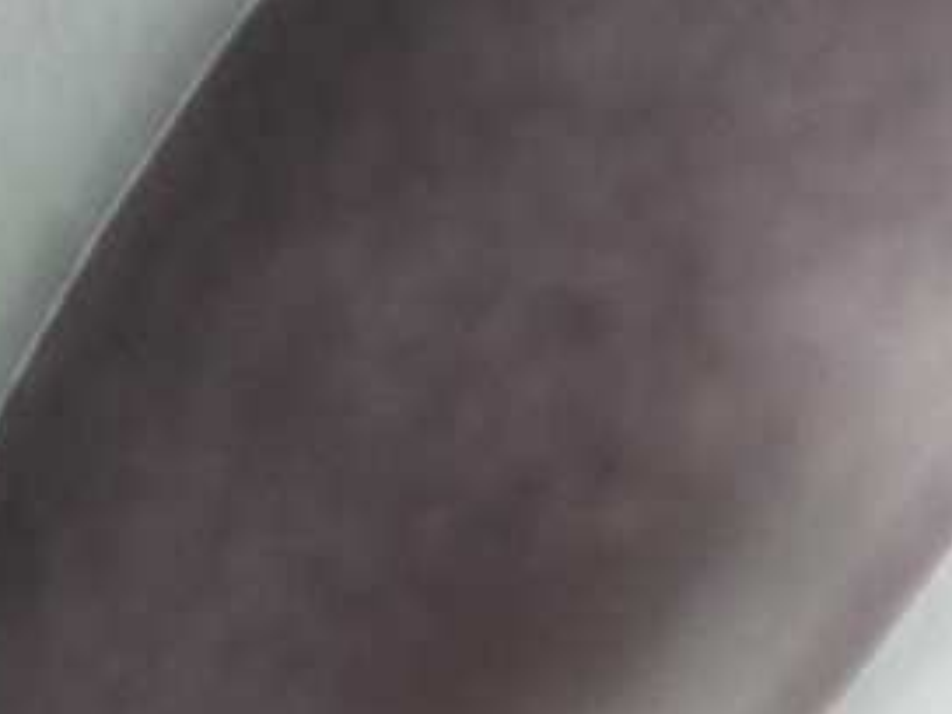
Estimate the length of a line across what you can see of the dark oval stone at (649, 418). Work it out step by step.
Actual size ≈ 5.3 cm
Opposite edges: (178, 103), (916, 596)
Size in the image = sqrt((916 - 178)^2 + (596 - 103)^2) = 888 px
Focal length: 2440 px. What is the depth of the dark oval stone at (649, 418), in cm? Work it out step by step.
Distance = focal length * actual size / size in the image = 2440 * 5.3 / 888 = 14.6 cm
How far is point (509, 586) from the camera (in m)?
0.143
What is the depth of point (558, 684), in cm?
14.4
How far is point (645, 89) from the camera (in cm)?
14.0
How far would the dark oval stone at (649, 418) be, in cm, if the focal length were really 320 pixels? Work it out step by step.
Distance = focal length * actual size / size in the image = 320 * 5.3 / 888 = 1.9 cm
